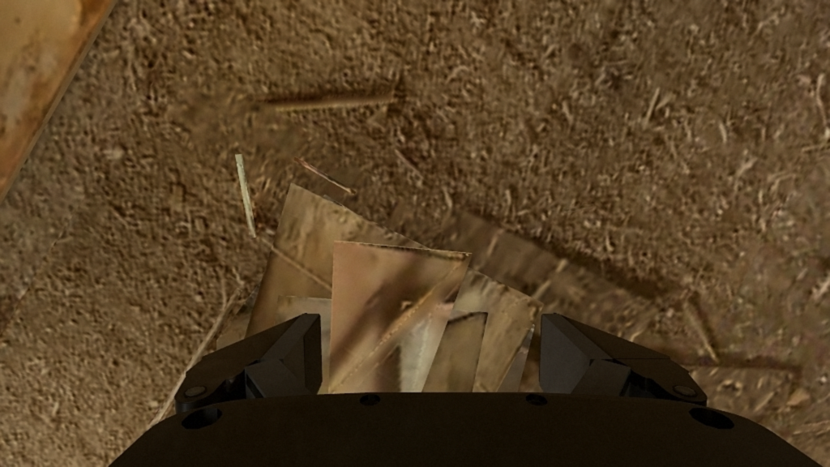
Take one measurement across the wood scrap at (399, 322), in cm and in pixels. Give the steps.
True size ~ 5.7 cm
Edges: (331, 316), (444, 327)
Size in the image = sqrt((444 - 331)**2 + (327 - 316)**2) = 114 px
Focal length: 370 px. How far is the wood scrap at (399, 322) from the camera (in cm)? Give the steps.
Distance = focal length * true size / size in the image = 370 * 5.7 / 114 = 18.5 cm
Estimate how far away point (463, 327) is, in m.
0.190
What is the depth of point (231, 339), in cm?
19.4
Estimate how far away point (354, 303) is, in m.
0.183
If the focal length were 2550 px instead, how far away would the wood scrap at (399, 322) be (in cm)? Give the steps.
Distance = focal length * true size / size in the image = 2550 * 5.7 / 114 = 127.5 cm
